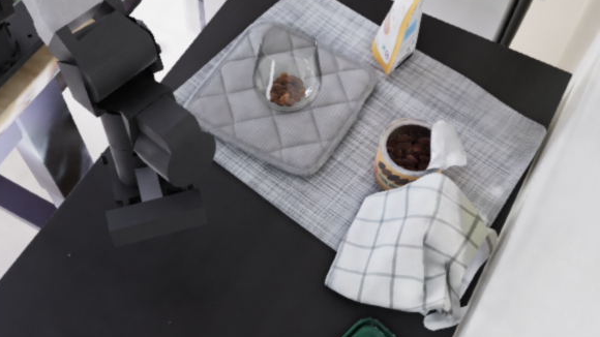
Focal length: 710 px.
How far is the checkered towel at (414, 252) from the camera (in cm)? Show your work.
Physical size ≈ 16.6 cm
Edges: (390, 308), (447, 177)
Size in the image = √((447 − 390)² + (308 − 177)²) = 143 px
Distance from the camera = focal length × physical size / size in the image = 710 × 16.6 / 143 = 82.4 cm
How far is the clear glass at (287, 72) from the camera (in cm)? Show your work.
Physical size ≈ 11.3 cm
Edges: (287, 21), (287, 111)
Size in the image = 111 − 21 = 90 px
Distance from the camera = focal length × physical size / size in the image = 710 × 11.3 / 90 = 89.1 cm
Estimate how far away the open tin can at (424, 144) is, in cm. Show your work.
Physical size ≈ 10.5 cm
Edges: (374, 162), (455, 134)
Size in the image = √((455 − 374)² + (162 − 134)²) = 86 px
Distance from the camera = focal length × physical size / size in the image = 710 × 10.5 / 86 = 86.7 cm
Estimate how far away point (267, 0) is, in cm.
106.8
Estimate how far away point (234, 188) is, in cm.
91.1
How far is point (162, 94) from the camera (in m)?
0.63
